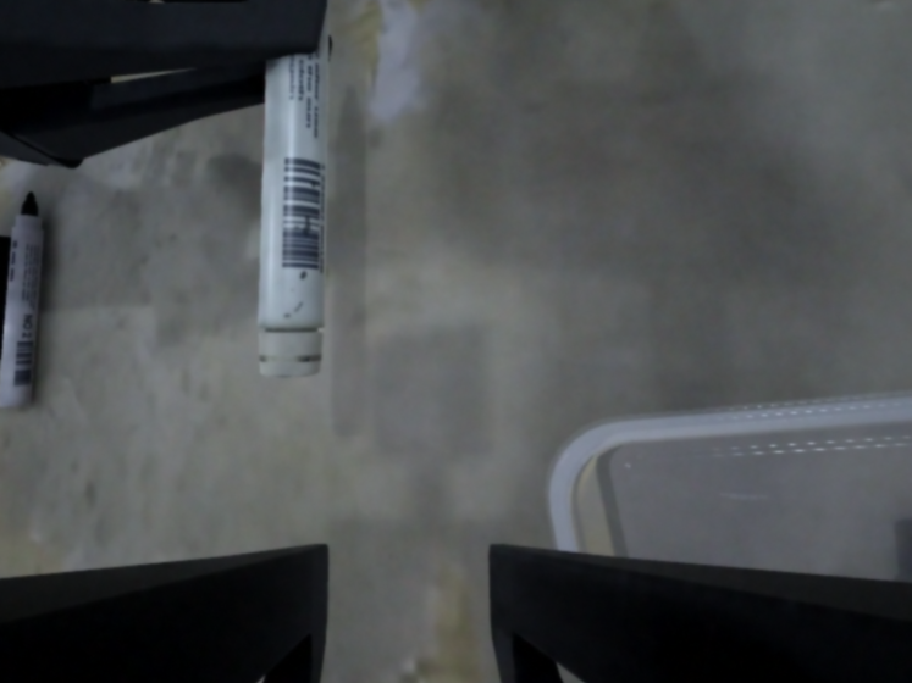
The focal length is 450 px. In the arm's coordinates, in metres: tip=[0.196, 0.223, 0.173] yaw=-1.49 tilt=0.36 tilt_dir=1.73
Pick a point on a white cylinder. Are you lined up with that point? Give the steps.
White cylinder: pixel (277, 353)
Going straight down, the gripper lands at: (492, 443)
Error right in the image ≈ -0.029 m
Error up in the image ≈ 0.038 m
Image right, in the arm's axes = (cos(yaw), sin(yaw)) = (cos(-1.49), sin(-1.49)) = (0.081, -0.997)
Image up, in the arm's axes = (-sin(yaw), cos(yaw)) = (0.997, 0.081)
Move = error right × image right + error up × image up = -0.029 × (0.081, -0.997) + 0.038 × (0.997, 0.081) = (0.036, 0.032) m
New position = tip + move = (0.196, 0.223) + (0.036, 0.032) = (0.232, 0.255) m
Length of the move = √(0.036² + 0.032²) = 0.048 m
Lined up (within 0.02 m)? 0.048 ≥ 0.02, so no
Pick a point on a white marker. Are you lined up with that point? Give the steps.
White marker: pixel (16, 336)
Going straight down, the gripper lands at: (492, 443)
Error right in the image ≈ -0.258 m
Error up in the image ≈ 0.036 m
Image right, in the arm's axes = (cos(yaw), sin(yaw)) = (cos(-1.49), sin(-1.49)) = (0.081, -0.997)
Image up, in the arm's axes = (-sin(yaw), cos(yaw)) = (0.997, 0.081)
Move = error right × image right + error up × image up = -0.258 × (0.081, -0.997) + 0.036 × (0.997, 0.081) = (0.015, 0.260) m
New position = tip + move = (0.196, 0.223) + (0.015, 0.260) = (0.211, 0.483) m
Length of the move = √(0.015² + 0.260²) = 0.260 m
Lined up (within 0.02 m)? 0.260 ≥ 0.02, so no
